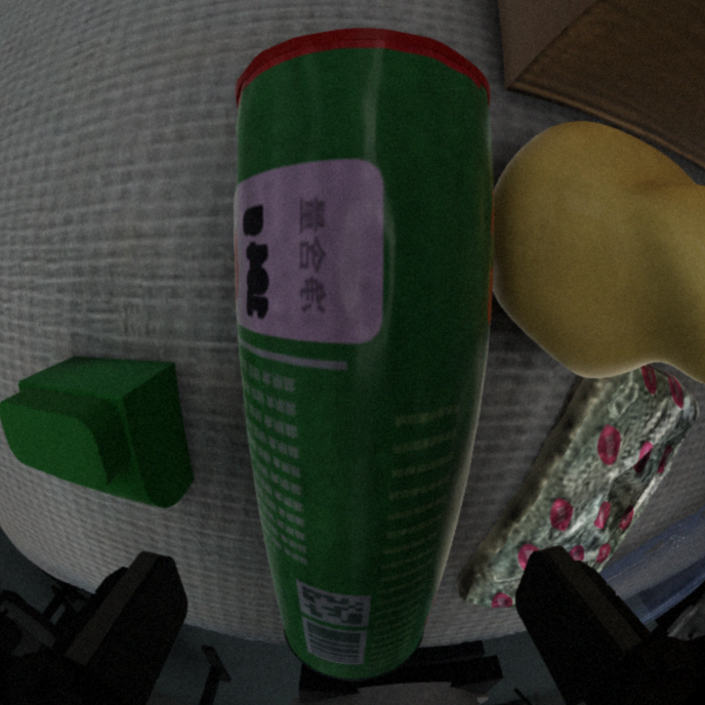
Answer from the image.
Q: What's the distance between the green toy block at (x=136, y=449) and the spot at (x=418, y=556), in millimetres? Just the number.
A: 94
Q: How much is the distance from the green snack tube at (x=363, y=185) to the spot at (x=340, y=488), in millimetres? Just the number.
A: 57
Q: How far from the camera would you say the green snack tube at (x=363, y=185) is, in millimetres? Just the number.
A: 51
